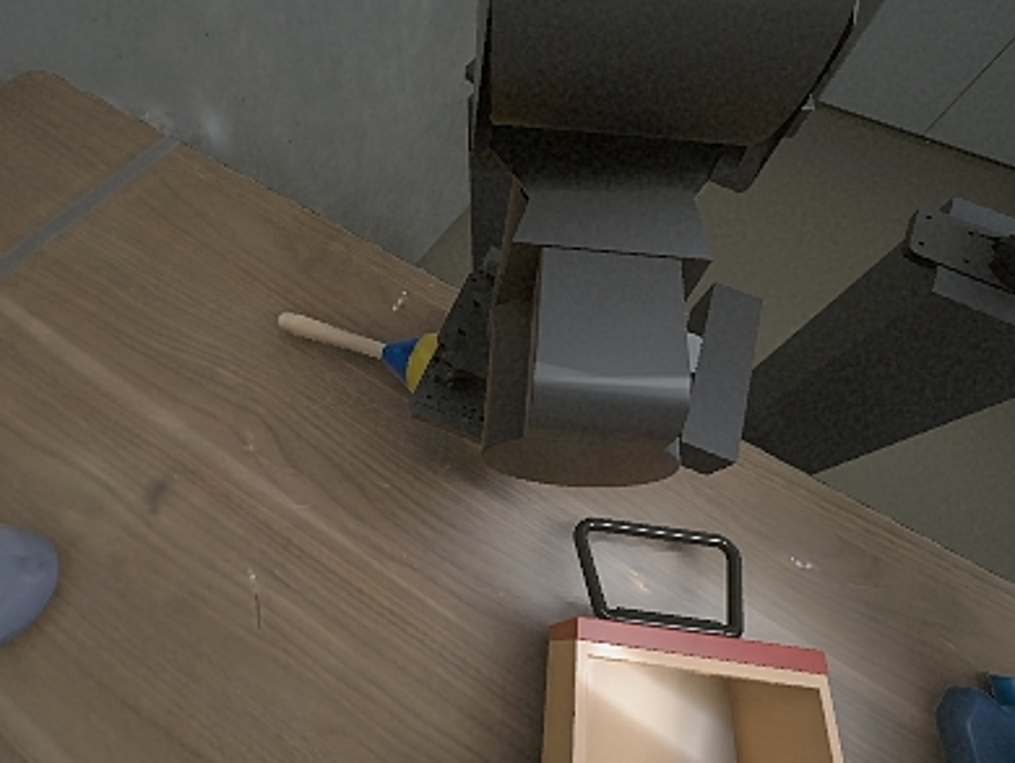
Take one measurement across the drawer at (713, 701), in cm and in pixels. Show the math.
Real size: about 12.9 cm
Endpoints: (547, 701), (832, 701)
Size in pixels = 832 - 547 = 285 px
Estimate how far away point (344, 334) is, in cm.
35.6
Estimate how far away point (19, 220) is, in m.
0.43
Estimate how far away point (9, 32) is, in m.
0.49
